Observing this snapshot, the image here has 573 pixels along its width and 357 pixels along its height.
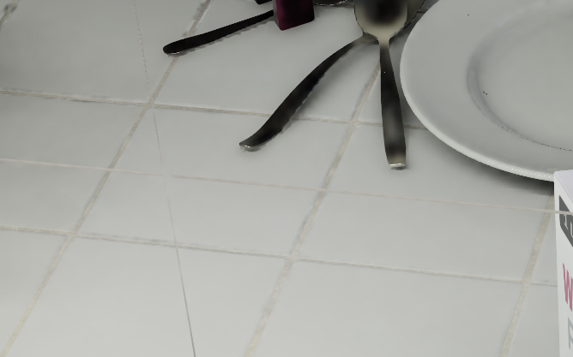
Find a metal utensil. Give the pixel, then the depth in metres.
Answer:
(280, 116), 1.167 metres

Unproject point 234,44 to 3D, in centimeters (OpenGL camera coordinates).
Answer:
(-2.8, 7.3, -123.4)

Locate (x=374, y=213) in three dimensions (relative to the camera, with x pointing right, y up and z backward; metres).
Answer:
(0.042, -0.017, -1.101)

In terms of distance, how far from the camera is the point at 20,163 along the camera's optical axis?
1.165m

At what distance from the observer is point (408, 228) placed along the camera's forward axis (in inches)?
42.89

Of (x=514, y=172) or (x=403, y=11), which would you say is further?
(x=403, y=11)

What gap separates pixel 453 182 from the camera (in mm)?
1114

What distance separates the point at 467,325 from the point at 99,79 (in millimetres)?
289

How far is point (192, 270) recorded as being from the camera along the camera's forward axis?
3.546 ft

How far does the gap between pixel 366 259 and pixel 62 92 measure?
0.226m

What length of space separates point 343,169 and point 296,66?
0.323 ft

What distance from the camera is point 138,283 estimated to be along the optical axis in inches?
42.39

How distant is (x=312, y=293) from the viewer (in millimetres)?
1058

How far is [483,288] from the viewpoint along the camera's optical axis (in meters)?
1.048

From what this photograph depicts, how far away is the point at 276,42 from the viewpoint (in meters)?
1.231

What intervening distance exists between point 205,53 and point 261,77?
1.61 inches

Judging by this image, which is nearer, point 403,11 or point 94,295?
point 94,295
